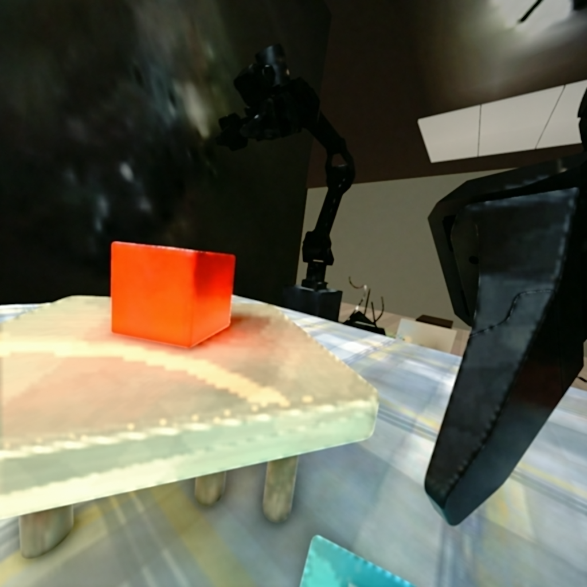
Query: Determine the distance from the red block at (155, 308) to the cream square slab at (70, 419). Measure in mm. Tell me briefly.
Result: Roughly 38 mm in a straight line.
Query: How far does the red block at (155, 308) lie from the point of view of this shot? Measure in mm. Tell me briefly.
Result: 74 mm.
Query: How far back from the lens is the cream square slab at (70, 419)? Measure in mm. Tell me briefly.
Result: About 40 mm from the camera.
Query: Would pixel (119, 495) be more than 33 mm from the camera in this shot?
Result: yes
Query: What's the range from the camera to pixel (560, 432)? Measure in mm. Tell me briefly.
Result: 136 mm, roughly.
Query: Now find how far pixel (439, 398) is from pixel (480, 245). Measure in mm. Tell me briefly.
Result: ~130 mm
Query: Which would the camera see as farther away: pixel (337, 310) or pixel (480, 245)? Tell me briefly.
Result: pixel (337, 310)
